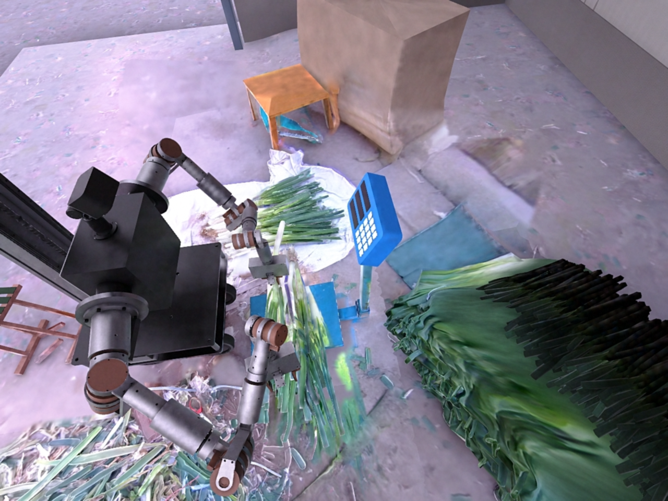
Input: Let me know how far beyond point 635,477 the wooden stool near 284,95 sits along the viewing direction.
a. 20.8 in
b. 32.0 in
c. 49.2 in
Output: c
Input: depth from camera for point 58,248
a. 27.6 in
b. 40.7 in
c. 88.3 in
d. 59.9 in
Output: b
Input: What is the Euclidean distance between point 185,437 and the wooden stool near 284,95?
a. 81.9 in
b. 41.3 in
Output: a
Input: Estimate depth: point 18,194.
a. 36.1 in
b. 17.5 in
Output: a
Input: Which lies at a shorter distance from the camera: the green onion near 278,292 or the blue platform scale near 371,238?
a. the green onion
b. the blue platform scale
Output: b
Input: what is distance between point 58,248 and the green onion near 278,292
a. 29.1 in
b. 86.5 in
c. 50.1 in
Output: a
